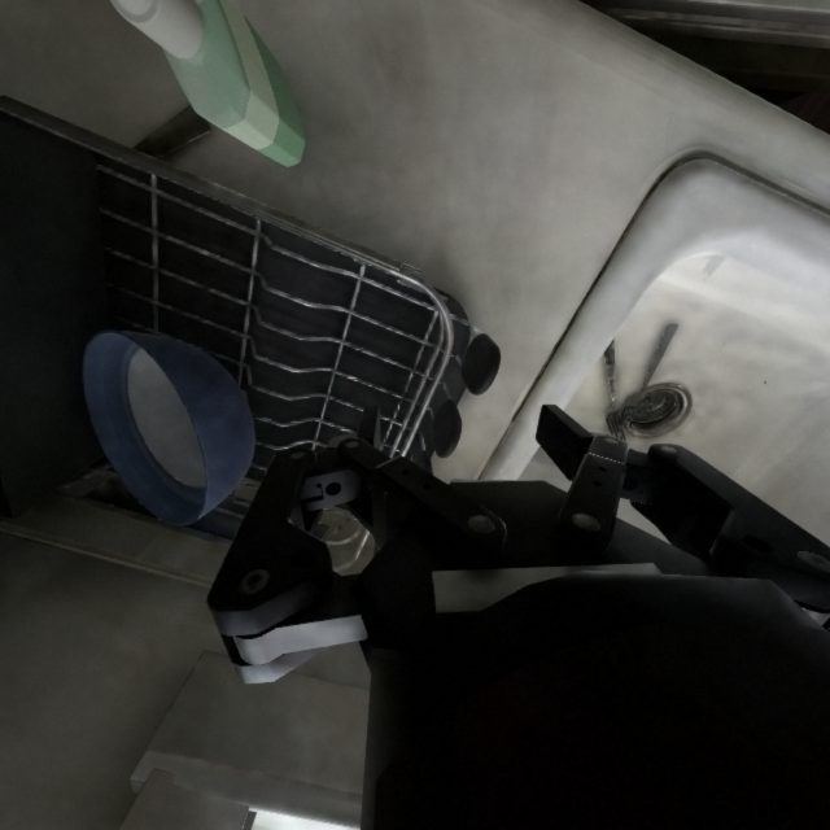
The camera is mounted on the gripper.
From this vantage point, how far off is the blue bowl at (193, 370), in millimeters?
227 mm
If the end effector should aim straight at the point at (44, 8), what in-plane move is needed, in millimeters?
301 mm to the left, 260 mm up
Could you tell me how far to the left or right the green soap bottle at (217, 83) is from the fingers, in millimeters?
131 mm to the left
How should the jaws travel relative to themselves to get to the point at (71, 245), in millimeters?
285 mm to the left, 91 mm up, 131 mm forward
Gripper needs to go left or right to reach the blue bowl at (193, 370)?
Left
